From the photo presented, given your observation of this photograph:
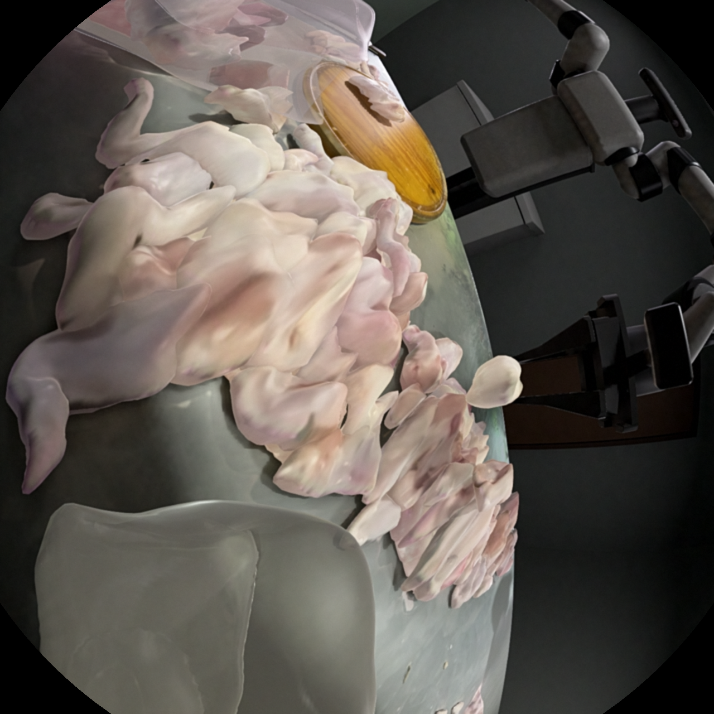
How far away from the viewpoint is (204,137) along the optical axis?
5.21 inches

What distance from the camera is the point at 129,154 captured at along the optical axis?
11.8cm

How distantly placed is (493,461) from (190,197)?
34.3 cm

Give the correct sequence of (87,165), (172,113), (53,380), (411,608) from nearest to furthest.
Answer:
(53,380), (87,165), (172,113), (411,608)

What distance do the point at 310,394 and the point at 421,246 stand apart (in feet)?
0.936

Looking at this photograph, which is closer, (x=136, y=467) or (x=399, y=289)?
(x=136, y=467)

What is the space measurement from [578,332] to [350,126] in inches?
12.61

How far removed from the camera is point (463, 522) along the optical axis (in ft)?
0.816

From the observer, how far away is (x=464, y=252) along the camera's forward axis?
0.481m

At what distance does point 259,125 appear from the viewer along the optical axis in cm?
17.4

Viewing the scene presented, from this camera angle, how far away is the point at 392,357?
0.209m

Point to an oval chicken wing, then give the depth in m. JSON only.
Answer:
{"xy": [490, 385], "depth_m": 0.178}

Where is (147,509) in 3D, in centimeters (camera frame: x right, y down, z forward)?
(-12.4, 9.0, 13.0)

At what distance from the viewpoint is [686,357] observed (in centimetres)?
8.0

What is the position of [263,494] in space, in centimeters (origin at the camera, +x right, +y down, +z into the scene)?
(-6.5, 9.5, 18.5)

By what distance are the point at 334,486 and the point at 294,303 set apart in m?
0.131

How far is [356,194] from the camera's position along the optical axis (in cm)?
26.2

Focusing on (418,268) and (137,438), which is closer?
(137,438)
